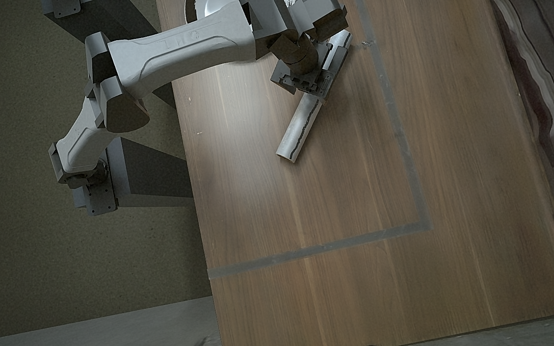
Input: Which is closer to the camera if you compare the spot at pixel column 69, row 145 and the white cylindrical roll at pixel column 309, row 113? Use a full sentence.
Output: In the depth comparison of the spot at pixel column 69, row 145 and the white cylindrical roll at pixel column 309, row 113, the closer one is the spot at pixel column 69, row 145.
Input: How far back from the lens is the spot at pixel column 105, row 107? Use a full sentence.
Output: The photo places the spot at pixel column 105, row 107 at a depth of 43.6 cm.
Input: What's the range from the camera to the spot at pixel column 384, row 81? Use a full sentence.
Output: From the viewpoint of this photo, the spot at pixel column 384, row 81 is 74.4 cm away.
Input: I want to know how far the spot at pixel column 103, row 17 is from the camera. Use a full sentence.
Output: The photo places the spot at pixel column 103, row 17 at a depth of 90.3 cm.
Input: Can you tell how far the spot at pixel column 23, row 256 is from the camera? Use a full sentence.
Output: Seen from the camera, the spot at pixel column 23, row 256 lies at a depth of 170.4 cm.
